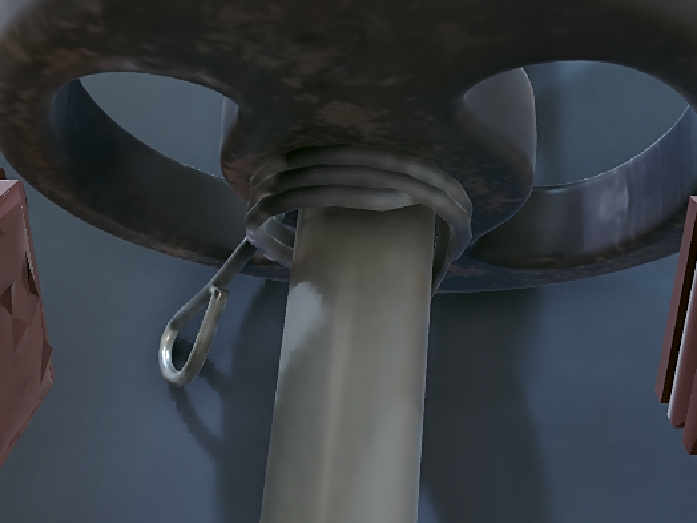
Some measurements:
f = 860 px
depth from camera for the spring clip at pixel [405, 186]
Answer:
~14.8 cm.
depth from camera for the point at [117, 88]
Answer:
~26.6 cm.
depth from camera for the point at [291, 16]
Answer:
~11.4 cm.
depth from camera for the point at [65, 398]
Answer:
~23.2 cm.
depth from camera for the point at [422, 141]
Answer:
~14.7 cm.
depth from camera for the point at [202, 151]
Answer:
~25.8 cm.
Can you tell me which is farther away, the point at [689, 228] or the point at [511, 495]?
Answer:
The point at [511, 495].
